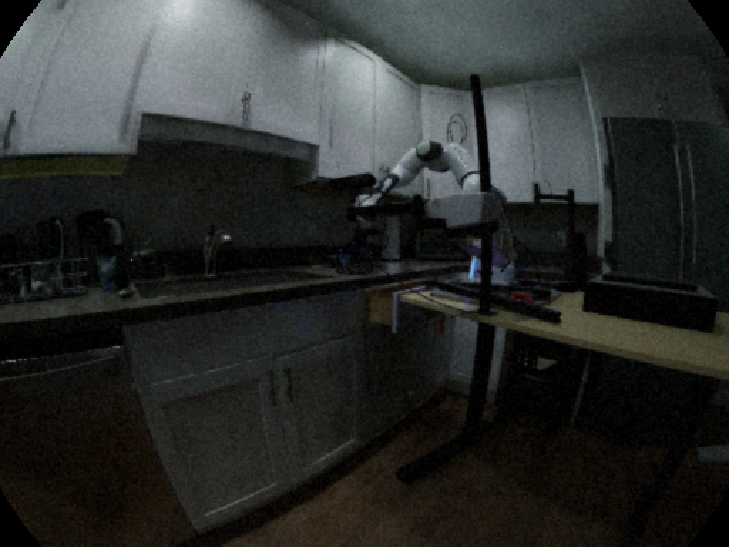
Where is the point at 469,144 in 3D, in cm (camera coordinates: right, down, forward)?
(78.4, -96.5, 194.3)

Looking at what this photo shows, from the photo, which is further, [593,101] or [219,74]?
[593,101]

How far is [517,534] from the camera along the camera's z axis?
68.9 cm

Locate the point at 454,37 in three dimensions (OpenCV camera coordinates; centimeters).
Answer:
(59.2, -154.4, 140.8)

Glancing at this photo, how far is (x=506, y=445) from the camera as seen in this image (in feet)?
4.206

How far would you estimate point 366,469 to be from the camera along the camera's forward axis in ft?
3.914

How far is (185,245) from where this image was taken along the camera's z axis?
1.140 metres

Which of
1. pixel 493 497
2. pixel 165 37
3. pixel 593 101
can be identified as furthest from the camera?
pixel 593 101

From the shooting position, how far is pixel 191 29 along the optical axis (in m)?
0.715

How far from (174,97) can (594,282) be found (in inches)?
59.68

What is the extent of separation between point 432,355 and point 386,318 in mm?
681

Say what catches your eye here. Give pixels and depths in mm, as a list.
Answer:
- cabinet door (198, 425): 651 mm

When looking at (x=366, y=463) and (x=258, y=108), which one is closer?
(x=258, y=108)

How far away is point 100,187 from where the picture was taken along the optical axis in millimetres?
805

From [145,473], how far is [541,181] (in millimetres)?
2419

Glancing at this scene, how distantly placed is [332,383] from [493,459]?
37.79 inches

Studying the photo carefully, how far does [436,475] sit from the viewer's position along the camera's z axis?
44.43 inches

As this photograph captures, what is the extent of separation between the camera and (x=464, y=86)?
205.1 cm
